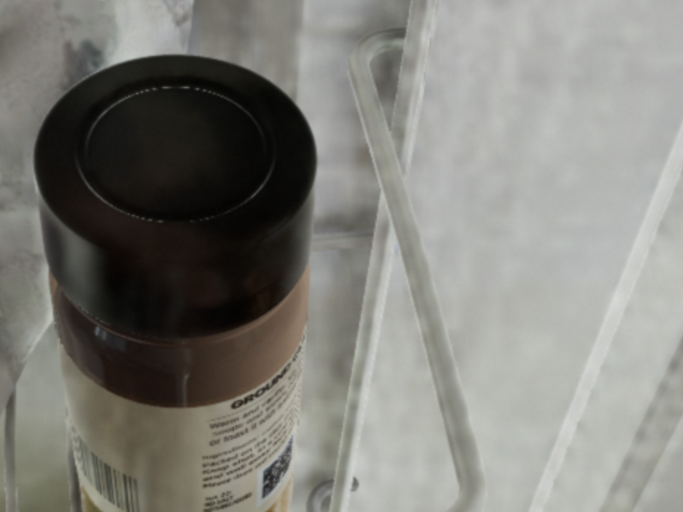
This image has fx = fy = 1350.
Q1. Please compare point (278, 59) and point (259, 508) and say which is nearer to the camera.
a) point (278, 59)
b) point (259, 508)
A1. b)

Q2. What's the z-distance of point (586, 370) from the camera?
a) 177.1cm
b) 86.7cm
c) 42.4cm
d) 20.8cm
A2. c)

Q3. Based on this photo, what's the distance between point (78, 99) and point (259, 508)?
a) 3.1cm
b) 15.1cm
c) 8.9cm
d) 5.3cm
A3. c)

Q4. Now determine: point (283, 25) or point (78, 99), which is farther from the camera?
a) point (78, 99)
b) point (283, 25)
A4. b)

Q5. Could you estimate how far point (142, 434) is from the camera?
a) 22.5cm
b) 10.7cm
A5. a)

